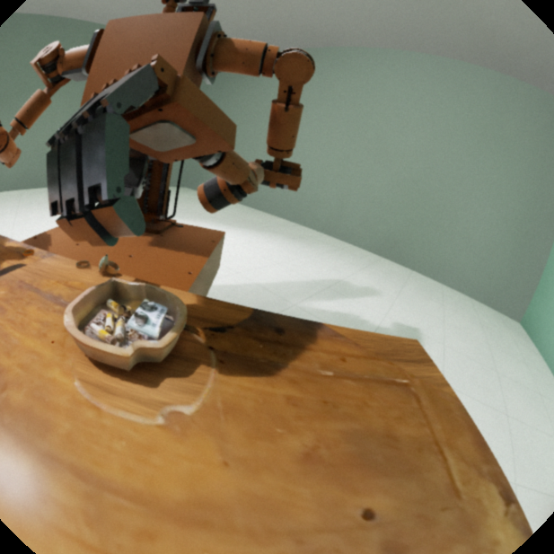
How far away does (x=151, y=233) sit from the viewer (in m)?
0.778

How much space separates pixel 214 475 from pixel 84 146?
23.5 centimetres

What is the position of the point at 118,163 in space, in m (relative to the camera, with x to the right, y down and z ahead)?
(-0.109, -0.078, 0.139)

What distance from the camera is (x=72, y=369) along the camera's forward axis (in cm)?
14.5

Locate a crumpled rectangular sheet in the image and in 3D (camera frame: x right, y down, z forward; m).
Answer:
[140, 320], at (-0.113, 0.037, 0.188)

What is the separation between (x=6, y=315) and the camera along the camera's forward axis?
15.1 centimetres

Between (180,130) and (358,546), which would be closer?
(358,546)

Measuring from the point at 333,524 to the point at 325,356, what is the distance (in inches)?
6.73

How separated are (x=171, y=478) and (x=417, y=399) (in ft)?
0.757

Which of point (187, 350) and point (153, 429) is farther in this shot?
point (187, 350)

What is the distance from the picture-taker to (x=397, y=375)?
24.4 cm

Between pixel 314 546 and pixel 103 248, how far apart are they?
2.420 ft

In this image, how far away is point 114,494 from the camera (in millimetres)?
81

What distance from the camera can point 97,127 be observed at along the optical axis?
0.398 feet

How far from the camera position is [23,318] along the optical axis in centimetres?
16.1

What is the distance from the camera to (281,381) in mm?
208

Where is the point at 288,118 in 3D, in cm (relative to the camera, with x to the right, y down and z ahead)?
(3.0, -39.0, 53.8)

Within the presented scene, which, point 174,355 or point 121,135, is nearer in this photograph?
point 121,135
